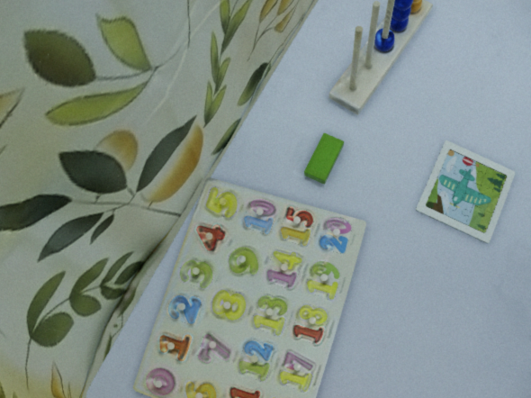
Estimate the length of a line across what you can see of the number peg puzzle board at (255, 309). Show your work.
Actual size ≈ 21.3 cm
Edges: (169, 282), (334, 335)
Apparent size = √((334 - 169)² + (335 - 282)²) = 173 px
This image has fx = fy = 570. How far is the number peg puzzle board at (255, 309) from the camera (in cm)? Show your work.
Distance = focal length × actual size / apparent size = 570 × 21.3 / 173 = 70.2 cm
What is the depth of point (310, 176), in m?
0.731
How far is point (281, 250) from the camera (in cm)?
69.7
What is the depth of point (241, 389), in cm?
63.6
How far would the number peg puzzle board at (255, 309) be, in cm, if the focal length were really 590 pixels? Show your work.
Distance = focal length × actual size / apparent size = 590 × 21.3 / 173 = 72.6 cm
